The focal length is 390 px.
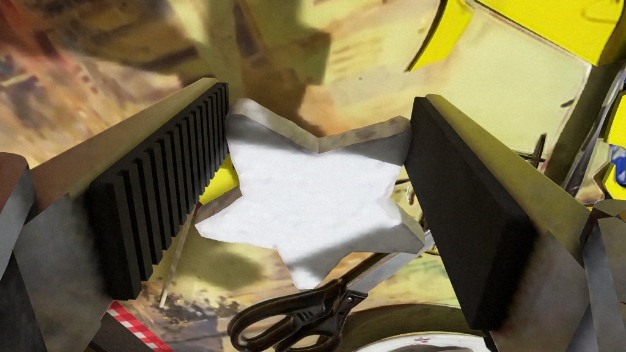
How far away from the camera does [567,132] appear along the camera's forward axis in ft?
0.580

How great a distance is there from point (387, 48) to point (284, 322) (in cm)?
22.2

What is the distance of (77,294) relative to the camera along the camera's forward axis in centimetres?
4.9

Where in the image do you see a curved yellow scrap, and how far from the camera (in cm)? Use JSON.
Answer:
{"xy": [433, 51], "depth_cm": 15.3}

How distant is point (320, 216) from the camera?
0.409 feet

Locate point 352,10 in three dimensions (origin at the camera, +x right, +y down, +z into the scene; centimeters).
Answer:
(1.5, -6.4, 14.8)

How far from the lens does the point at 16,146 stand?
19.9cm

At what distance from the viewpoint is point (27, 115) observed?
186mm

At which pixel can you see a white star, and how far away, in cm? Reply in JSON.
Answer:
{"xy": [335, 217], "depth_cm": 12.5}

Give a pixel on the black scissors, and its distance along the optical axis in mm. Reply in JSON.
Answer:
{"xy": [311, 310], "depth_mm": 263}

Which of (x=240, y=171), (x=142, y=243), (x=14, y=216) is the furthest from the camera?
(x=240, y=171)

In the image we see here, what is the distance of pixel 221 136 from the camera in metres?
0.103

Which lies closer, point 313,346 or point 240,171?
point 240,171

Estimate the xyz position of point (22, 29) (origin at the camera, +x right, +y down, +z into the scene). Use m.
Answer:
(-0.120, -0.061, 0.159)

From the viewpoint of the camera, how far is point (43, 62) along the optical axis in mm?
168

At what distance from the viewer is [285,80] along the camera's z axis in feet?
0.550

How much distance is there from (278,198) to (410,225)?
0.045 metres

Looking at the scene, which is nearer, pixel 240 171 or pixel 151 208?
pixel 151 208

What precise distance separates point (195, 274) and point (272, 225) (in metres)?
0.157
